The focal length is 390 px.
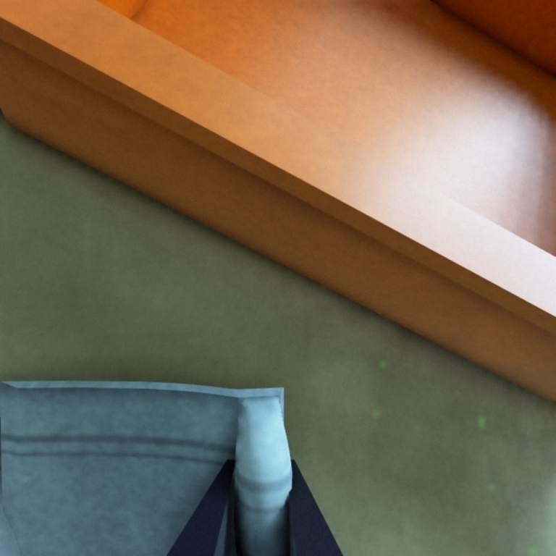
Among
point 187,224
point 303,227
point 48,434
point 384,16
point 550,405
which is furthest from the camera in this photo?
point 384,16

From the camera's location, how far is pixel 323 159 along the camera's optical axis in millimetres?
116

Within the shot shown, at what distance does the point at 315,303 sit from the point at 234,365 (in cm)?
4.8

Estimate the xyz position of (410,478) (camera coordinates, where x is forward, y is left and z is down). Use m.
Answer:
(0.168, -0.056, 0.085)

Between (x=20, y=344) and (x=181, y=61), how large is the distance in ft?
0.37

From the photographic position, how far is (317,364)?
17.4 cm

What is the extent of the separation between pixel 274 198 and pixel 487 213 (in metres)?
0.15

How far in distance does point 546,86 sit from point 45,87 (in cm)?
33.9

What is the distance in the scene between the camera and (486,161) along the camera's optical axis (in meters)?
0.25

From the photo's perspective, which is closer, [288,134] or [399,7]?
[288,134]

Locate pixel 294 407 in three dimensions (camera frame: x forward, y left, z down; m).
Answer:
(0.164, -0.007, 0.054)

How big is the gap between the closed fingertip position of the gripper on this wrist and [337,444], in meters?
0.07

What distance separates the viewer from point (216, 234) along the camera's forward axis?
0.18 metres

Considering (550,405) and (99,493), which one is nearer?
(99,493)

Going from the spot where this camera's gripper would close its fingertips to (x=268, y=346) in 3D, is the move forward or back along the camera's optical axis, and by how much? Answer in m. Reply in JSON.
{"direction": "forward", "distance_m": 0.071}

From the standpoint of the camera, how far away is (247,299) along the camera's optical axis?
176mm

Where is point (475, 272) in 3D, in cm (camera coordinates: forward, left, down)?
(11.7, -5.9, -0.2)

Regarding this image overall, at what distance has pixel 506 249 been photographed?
0.12 m

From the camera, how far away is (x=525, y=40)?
297 millimetres

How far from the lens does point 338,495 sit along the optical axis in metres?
0.16

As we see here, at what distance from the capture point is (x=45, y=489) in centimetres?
10.6

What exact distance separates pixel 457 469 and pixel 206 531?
0.14 metres

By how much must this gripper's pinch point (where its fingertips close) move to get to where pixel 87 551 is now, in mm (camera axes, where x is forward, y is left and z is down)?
(7, 47, 26)

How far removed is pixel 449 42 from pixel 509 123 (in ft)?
0.24

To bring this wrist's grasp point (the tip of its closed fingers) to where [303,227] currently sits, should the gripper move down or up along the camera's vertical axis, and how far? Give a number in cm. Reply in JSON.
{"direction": "up", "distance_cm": 6.8}

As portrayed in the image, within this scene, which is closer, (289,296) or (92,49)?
(92,49)

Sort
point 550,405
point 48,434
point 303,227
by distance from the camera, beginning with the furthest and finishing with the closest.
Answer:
point 550,405, point 303,227, point 48,434
